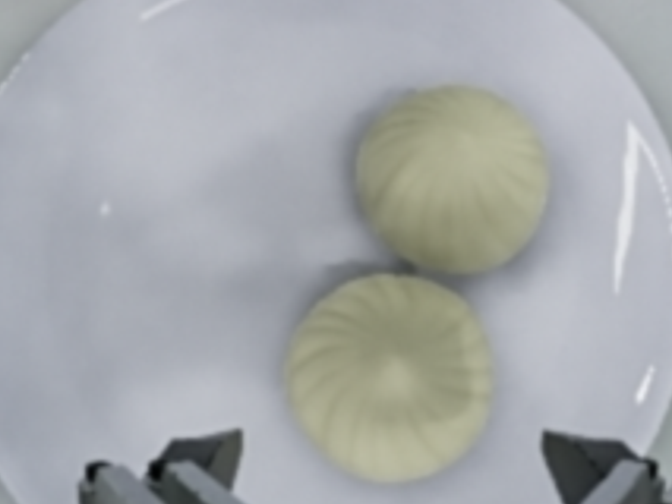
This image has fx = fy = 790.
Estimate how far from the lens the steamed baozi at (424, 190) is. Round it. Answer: 0.29 m
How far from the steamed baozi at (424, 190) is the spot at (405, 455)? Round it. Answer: 0.10 m
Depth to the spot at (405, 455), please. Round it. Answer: 0.27 m
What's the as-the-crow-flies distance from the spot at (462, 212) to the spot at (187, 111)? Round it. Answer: 0.14 m
